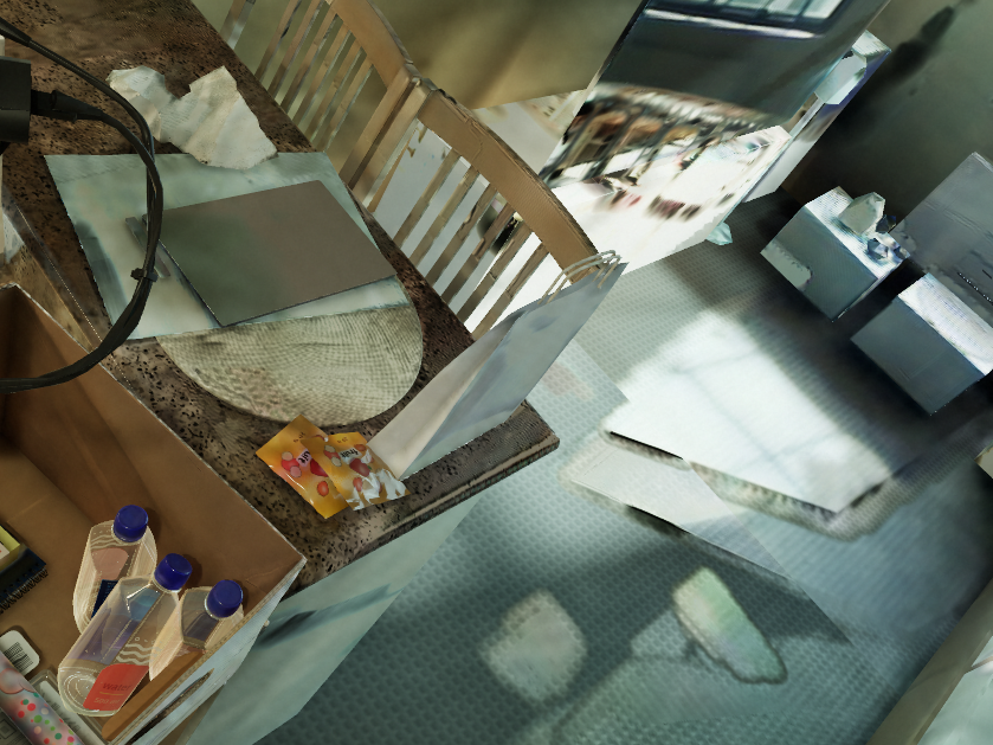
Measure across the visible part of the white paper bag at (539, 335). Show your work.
True size ≈ 35.2 cm
Opposite edges: (390, 469), (622, 263)
Apparent size = √((622 - 390)² + (469 - 263)²) = 310 px
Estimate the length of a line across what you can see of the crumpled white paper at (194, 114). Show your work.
True size ≈ 14.2 cm
Opposite edges: (161, 143), (235, 79)
Apparent size = √((235 - 161)² + (143 - 79)²) = 98 px
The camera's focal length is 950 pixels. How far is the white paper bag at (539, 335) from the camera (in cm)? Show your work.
Distance from the camera = focal length × true size / apparent size = 950 × 35.2 / 310 = 107.9 cm
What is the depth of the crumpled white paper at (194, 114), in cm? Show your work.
Distance from the camera = focal length × true size / apparent size = 950 × 14.2 / 98 = 137.7 cm
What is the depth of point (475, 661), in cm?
215.1
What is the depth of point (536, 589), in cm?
234.6
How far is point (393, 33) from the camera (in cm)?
159.6
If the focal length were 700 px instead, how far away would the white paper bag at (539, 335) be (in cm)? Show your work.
Distance from the camera = focal length × true size / apparent size = 700 × 35.2 / 310 = 79.5 cm
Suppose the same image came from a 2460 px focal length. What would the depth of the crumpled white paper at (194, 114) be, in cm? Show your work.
Distance from the camera = focal length × true size / apparent size = 2460 × 14.2 / 98 = 356.4 cm
